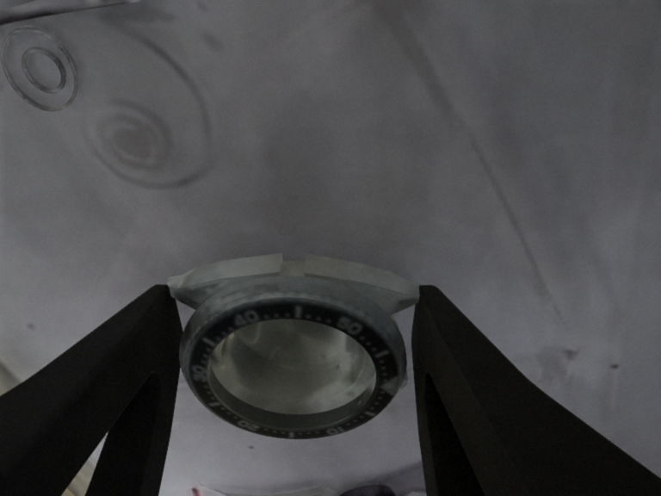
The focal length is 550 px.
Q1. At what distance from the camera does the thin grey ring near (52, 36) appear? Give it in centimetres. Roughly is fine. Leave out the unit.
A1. 9

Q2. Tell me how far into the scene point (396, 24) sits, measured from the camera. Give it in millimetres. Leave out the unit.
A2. 92

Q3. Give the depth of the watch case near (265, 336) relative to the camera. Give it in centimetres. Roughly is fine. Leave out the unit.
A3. 10

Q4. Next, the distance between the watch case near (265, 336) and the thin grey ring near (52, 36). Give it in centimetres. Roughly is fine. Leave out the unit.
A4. 6

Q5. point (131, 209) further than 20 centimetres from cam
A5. no

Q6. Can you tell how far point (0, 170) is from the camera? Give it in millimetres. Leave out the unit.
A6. 107

